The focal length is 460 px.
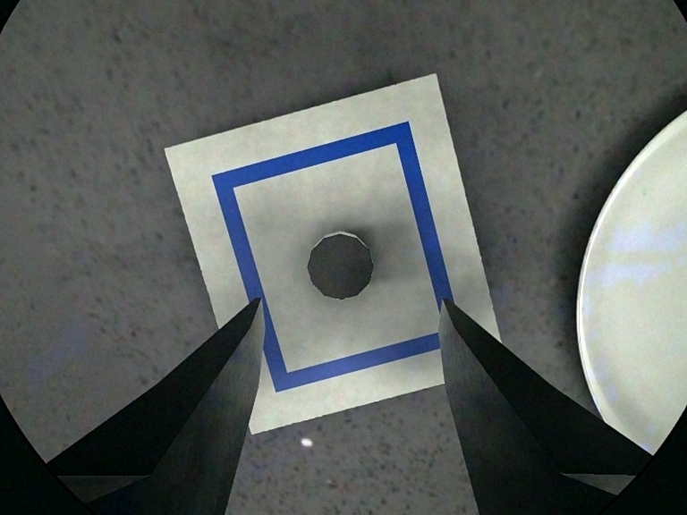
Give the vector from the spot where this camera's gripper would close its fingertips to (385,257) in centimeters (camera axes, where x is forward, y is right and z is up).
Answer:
(4.2, 1.2, 1.6)

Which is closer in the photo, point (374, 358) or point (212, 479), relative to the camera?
point (212, 479)

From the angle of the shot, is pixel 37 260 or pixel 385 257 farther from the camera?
pixel 37 260

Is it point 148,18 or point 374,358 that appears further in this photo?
point 148,18

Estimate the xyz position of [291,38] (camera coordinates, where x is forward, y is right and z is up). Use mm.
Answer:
(194, -22, 93)

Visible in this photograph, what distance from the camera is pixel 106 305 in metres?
0.204

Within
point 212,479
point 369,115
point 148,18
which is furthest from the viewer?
point 148,18

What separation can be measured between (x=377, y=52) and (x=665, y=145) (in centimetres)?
12.8

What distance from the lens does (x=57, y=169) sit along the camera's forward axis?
19.8 centimetres

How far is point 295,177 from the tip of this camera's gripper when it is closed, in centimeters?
6.1

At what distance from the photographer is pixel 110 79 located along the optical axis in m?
0.195

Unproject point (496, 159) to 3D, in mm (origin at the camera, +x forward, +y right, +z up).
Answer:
(200, 67, 43)

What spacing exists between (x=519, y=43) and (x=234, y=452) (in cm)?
19.2

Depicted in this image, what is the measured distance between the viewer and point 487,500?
88 mm

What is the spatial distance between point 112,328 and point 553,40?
0.754 feet

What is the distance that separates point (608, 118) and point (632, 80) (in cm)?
1.9

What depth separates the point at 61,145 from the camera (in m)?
0.197

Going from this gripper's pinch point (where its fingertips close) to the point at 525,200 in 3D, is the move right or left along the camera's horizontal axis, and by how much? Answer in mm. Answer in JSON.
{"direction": "right", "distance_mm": 78}

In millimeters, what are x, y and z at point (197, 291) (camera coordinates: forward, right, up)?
(204, -65, -15)

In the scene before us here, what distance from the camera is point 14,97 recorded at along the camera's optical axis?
19.5 centimetres

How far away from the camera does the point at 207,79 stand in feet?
0.640

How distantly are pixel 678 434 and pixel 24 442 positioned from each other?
2.0 cm

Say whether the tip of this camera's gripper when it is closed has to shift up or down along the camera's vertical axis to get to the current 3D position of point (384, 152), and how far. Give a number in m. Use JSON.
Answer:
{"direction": "up", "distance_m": 0.052}

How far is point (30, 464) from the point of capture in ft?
0.046

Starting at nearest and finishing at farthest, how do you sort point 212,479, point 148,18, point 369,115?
point 212,479
point 369,115
point 148,18

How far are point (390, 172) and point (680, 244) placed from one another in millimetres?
141

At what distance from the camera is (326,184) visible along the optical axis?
0.158m
